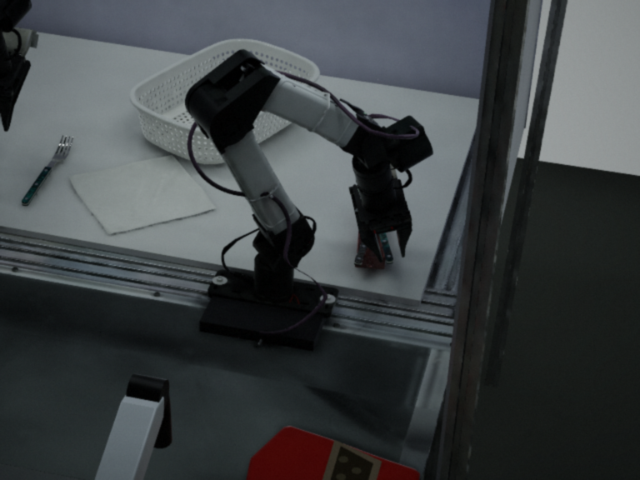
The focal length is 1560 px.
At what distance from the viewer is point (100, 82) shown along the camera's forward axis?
10.083 ft

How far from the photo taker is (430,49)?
121.03 inches

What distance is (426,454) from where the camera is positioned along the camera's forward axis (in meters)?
2.189

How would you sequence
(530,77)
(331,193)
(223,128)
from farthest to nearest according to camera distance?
(530,77) > (331,193) > (223,128)

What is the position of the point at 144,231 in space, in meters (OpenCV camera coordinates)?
(-0.297, -0.015, 2.639)

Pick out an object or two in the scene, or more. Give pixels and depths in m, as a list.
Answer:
- white napkin [130,203]: 2.706 m
- teal handled utensil [57,158]: 2.819 m

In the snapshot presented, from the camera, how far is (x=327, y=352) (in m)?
2.376

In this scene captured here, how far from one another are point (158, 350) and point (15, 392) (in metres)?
0.227

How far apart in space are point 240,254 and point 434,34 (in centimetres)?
72.4

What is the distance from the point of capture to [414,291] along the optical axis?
2.528 metres

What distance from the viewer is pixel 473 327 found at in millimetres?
2099

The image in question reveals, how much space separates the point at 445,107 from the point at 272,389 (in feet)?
3.127

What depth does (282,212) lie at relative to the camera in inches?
91.74

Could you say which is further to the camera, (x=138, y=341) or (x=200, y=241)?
(x=200, y=241)

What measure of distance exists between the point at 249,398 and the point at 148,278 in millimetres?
347

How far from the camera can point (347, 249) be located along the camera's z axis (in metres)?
2.620

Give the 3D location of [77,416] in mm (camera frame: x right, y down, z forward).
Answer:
(-346, 252, 2225)

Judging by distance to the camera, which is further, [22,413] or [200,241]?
[200,241]
